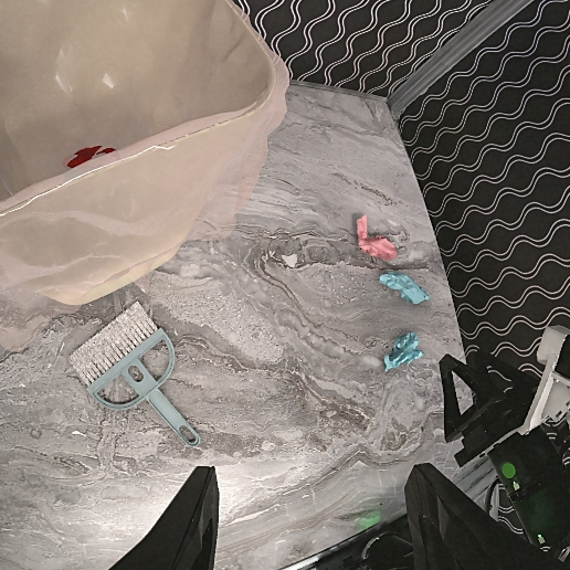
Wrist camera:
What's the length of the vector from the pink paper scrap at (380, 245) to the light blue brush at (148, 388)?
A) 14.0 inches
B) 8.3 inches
A) 14.0 inches
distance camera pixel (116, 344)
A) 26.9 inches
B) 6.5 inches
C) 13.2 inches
C) 13.2 inches
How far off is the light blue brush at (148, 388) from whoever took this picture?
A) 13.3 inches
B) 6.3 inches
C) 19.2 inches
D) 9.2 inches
A) 13.3 inches
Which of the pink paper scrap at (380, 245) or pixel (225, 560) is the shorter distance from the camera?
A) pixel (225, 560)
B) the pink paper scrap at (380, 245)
A) pixel (225, 560)
